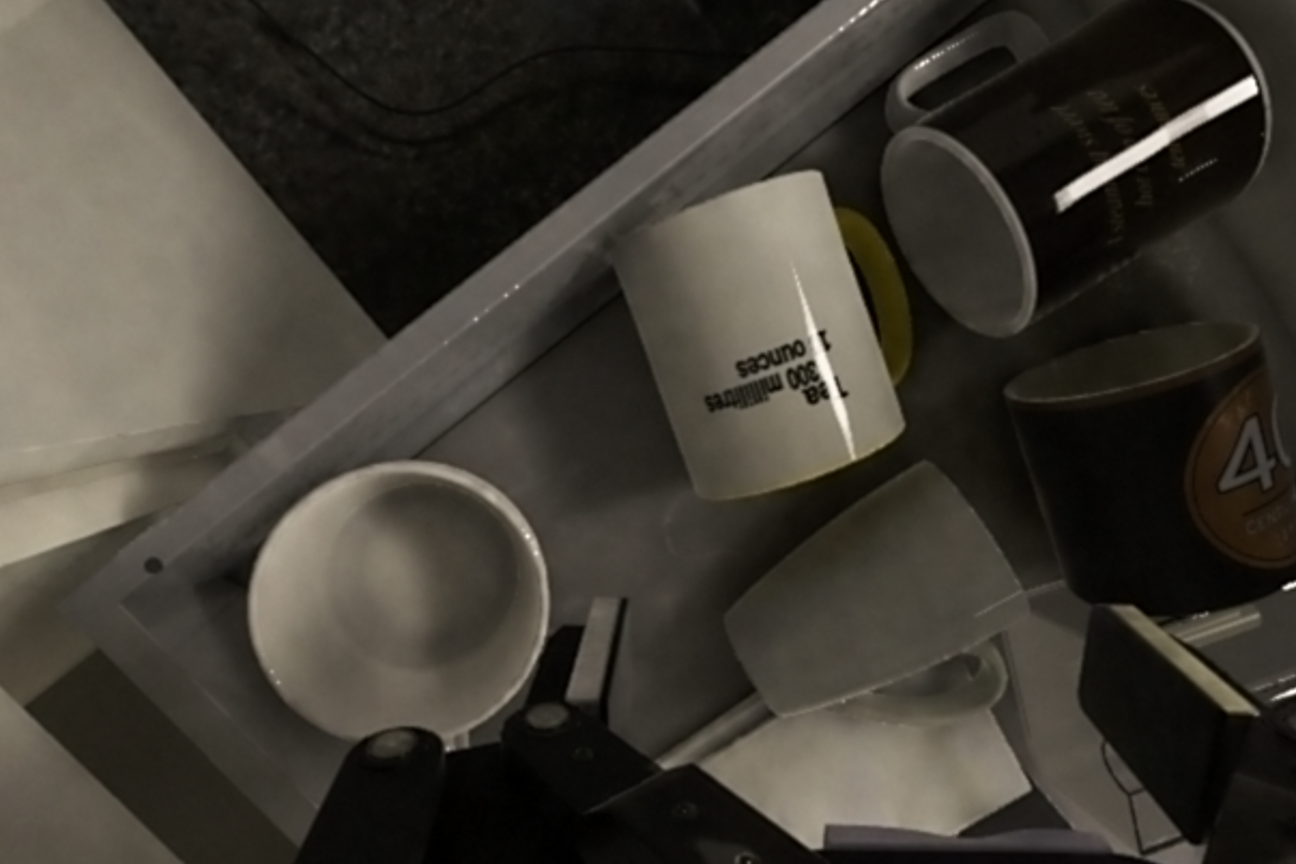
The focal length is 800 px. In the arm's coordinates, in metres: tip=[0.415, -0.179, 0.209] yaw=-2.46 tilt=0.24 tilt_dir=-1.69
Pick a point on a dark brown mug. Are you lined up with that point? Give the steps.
Dark brown mug: at (1019, 155)
Spot straight below the gripper: (694, 487)
Error right in the image ≈ 0.093 m
Error up in the image ≈ 0.121 m
Image right, in the arm's axes = (cos(yaw), sin(yaw)) = (cos(-2.46), sin(-2.46)) = (-0.777, -0.630)
Image up, in the arm's axes = (-sin(yaw), cos(yaw)) = (0.630, -0.777)
Move = error right × image right + error up × image up = 0.093 × (-0.777, -0.630) + 0.121 × (0.630, -0.777) = (0.004, -0.153) m
Target = tip + move = (0.415, -0.179) + (0.004, -0.153) = (0.419, -0.332) m
Distance to move = √(0.004² + (-0.153)²) = 0.153 m
Lined up (within 0.02 m)? 0.153 ≥ 0.02, so no
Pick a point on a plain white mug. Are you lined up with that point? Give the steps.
Plain white mug: at (867, 592)
Spot straight below the gripper: (694, 487)
Error right in the image ≈ 0.054 m
Error up in the image ≈ -0.029 m
Image right, in the arm's axes = (cos(yaw), sin(yaw)) = (cos(-2.46), sin(-2.46)) = (-0.777, -0.630)
Image up, in the arm's axes = (-sin(yaw), cos(yaw)) = (0.630, -0.777)
Move = error right × image right + error up × image up = 0.054 × (-0.777, -0.630) + (-0.029) × (0.630, -0.777) = (-0.060, -0.011) m
Target = tip + move = (0.415, -0.179) + (-0.060, -0.011) = (0.355, -0.190) m
Distance to move = √((-0.060)² + (-0.011)²) = 0.061 m
Lined up (within 0.02 m)? 0.061 ≥ 0.02, so no
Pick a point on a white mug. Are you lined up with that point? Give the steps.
White mug: at (759, 353)
Spot straight below the gripper: (694, 487)
Error right in the image ≈ 0.008 m
Error up in the image ≈ 0.056 m
Image right, in the arm's axes = (cos(yaw), sin(yaw)) = (cos(-2.46), sin(-2.46)) = (-0.777, -0.630)
Image up, in the arm's axes = (-sin(yaw), cos(yaw)) = (0.630, -0.777)
Move = error right × image right + error up × image up = 0.008 × (-0.777, -0.630) + 0.056 × (0.630, -0.777) = (0.029, -0.049) m
Target = tip + move = (0.415, -0.179) + (0.029, -0.049) = (0.444, -0.228) m
Distance to move = √(0.029² + (-0.049)²) = 0.057 m
Lined up (within 0.02 m)? 0.057 ≥ 0.02, so no
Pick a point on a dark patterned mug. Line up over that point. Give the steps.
Dark patterned mug: at (1168, 495)
Spot straight below the gripper: (694, 487)
Error right in the image ≈ 0.155 m
Error up in the image ≈ 0.007 m
Image right, in the arm's axes = (cos(yaw), sin(yaw)) = (cos(-2.46), sin(-2.46)) = (-0.777, -0.630)
Image up, in the arm's axes = (-sin(yaw), cos(yaw)) = (0.630, -0.777)
Move = error right × image right + error up × image up = 0.155 × (-0.777, -0.630) + 0.007 × (0.630, -0.777) = (-0.116, -0.103) m
Target = tip + move = (0.415, -0.179) + (-0.116, -0.103) = (0.299, -0.282) m
Distance to move = √((-0.116)² + (-0.103)²) = 0.155 m
Lined up before moving (within 0.02 m)? 0.155 ≥ 0.02, so no
